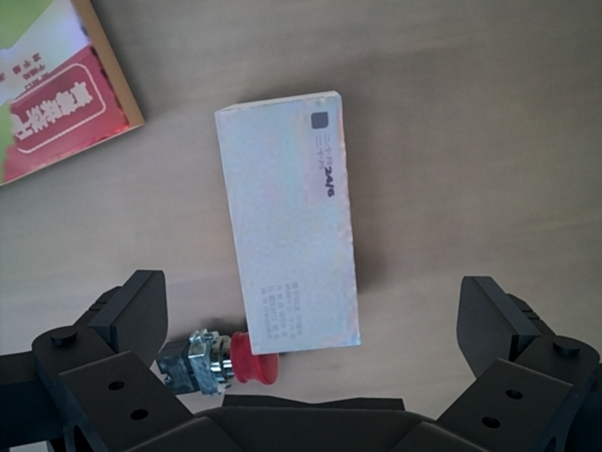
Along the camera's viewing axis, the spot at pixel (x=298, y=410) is 8 centimeters out.
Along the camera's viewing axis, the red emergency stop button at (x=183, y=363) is 31 centimeters out.
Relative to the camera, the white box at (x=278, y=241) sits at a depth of 25 centimeters.
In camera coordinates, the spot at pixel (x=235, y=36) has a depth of 28 centimeters.
